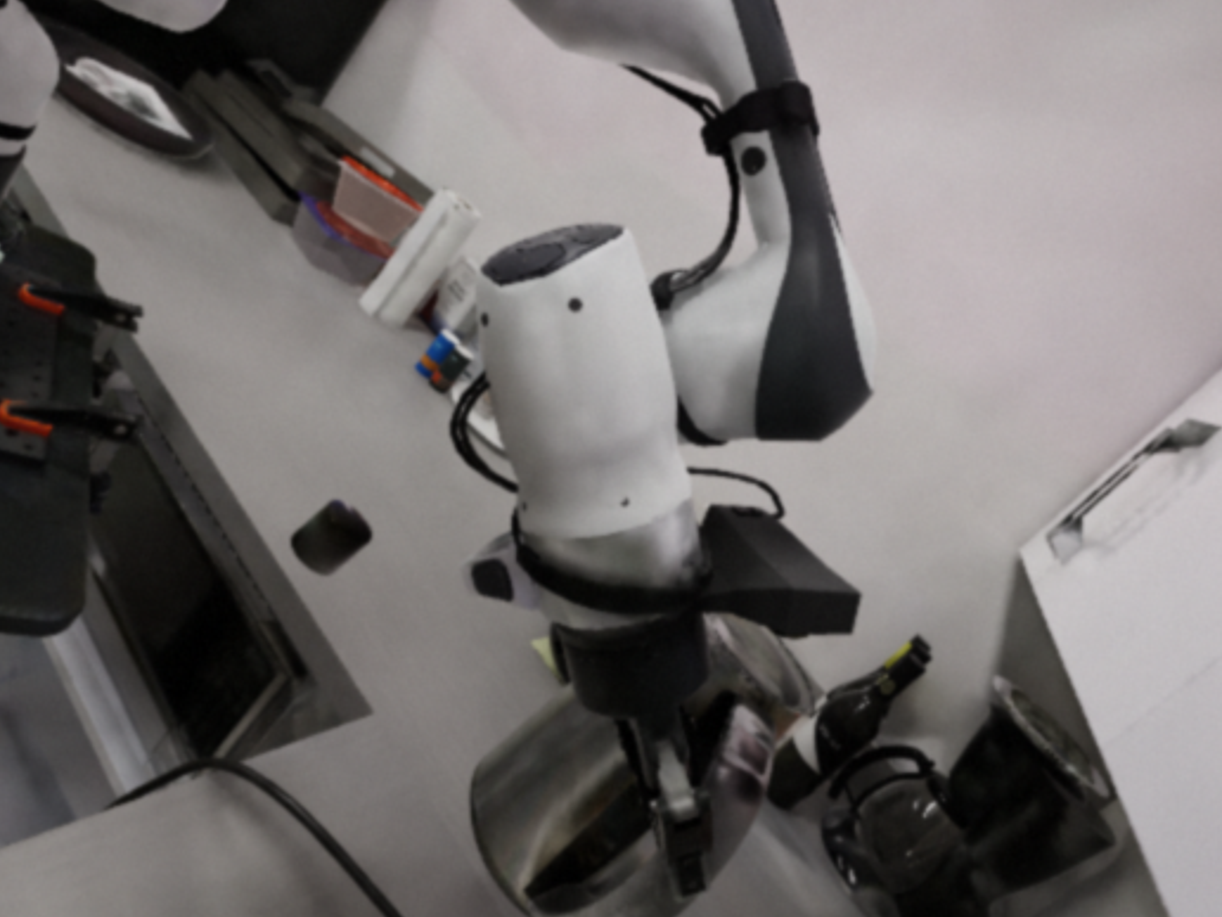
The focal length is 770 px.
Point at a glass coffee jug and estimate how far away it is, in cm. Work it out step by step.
Position in the image: (903, 828)
Endpoints: (857, 839), (947, 784)
Size in the image = sqrt((947 - 857)**2 + (839 - 784)**2) = 105 px
Actual size ~ 15.0 cm
Depth = focal length * actual size / size in the image = 770 * 15.0 / 105 = 110.0 cm
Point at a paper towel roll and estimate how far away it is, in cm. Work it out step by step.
Position in the image: (429, 235)
Endpoints: (376, 317), (464, 199)
Size in the image = sqrt((464 - 376)**2 + (317 - 199)**2) = 147 px
Actual size ~ 28.6 cm
Depth = focal length * actual size / size in the image = 770 * 28.6 / 147 = 149.8 cm
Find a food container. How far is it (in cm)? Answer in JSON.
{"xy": [358, 266], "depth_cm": 153.0}
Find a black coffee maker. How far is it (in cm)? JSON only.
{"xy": [998, 787], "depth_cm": 103.6}
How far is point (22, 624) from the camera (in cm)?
55.6
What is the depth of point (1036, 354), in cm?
121.2
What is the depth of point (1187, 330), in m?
1.128
